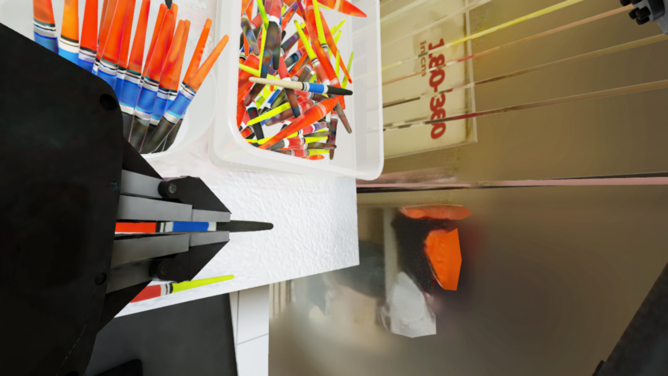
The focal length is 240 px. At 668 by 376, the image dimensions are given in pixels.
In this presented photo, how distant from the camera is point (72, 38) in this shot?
14.3cm

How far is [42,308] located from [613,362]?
9.31 inches

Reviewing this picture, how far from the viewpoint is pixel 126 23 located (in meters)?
0.15

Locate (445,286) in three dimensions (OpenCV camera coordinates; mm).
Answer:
(200, 176, 433)

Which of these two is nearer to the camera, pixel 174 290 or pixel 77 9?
pixel 77 9

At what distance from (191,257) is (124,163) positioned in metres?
0.05

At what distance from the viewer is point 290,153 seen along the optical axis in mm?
247

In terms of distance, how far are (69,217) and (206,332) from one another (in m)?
0.75

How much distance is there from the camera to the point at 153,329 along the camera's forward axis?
57.4 cm

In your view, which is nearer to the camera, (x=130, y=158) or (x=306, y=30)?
(x=130, y=158)

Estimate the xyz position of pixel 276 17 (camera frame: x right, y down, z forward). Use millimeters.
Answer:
(-53, -158, 223)

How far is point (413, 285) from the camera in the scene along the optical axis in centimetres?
50.2

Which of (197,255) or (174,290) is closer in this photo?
(197,255)

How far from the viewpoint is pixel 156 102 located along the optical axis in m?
0.17

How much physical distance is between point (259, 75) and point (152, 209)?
0.17 meters

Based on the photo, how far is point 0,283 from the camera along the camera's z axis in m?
0.04

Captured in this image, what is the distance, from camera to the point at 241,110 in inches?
9.09

